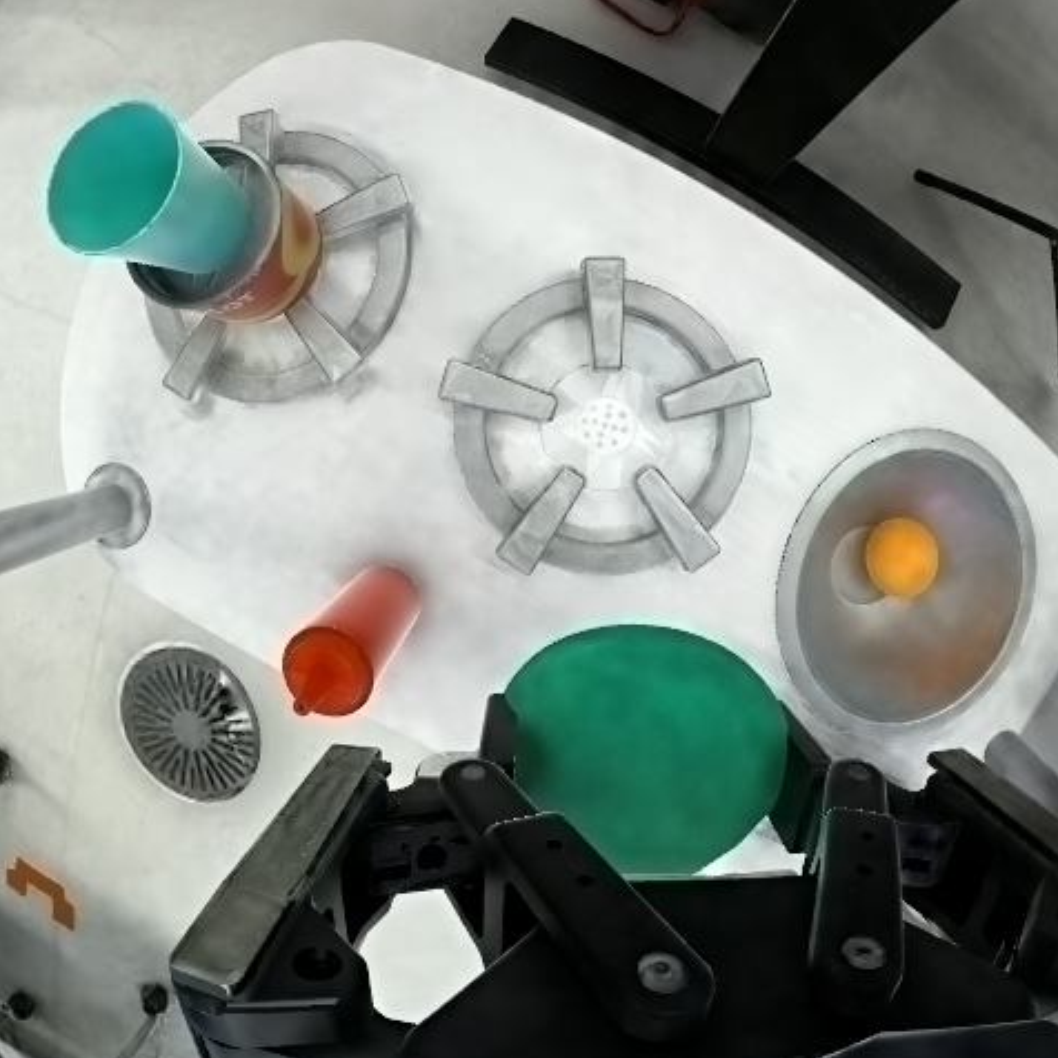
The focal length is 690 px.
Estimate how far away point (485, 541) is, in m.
0.311
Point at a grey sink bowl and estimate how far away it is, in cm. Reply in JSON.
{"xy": [894, 663], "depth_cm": 35.5}
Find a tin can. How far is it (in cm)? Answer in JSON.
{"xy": [296, 225], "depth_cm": 22.4}
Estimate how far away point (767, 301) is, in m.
0.276
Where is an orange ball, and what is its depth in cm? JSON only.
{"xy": [894, 550], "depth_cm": 32.5}
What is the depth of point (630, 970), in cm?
6.7
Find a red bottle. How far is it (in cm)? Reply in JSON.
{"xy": [338, 674], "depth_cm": 23.0}
